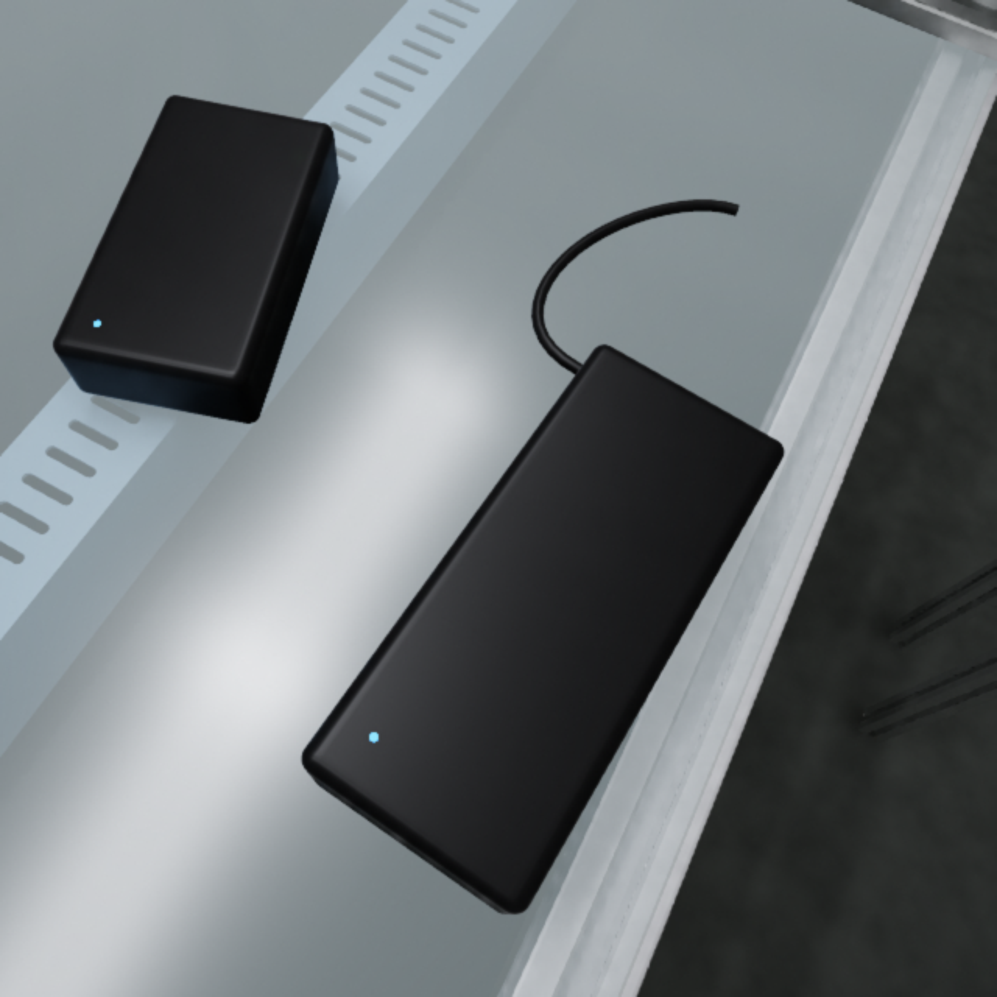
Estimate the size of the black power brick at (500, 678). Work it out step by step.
Physical span ≈ 14.8 cm
Opposite edges: (405, 847), (669, 380)
Apparent span = √((669 - 405)² + (847 - 380)²) = 536 px
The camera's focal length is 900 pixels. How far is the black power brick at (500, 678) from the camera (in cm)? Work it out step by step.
Depth = focal length × physical span / apparent span = 900 × 14.8 / 536 = 24.9 cm
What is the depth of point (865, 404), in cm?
31.8
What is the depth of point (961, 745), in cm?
106.4
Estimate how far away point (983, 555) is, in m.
1.172
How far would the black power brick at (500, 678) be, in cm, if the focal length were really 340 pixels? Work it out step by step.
Depth = focal length × physical span / apparent span = 340 × 14.8 / 536 = 9.4 cm
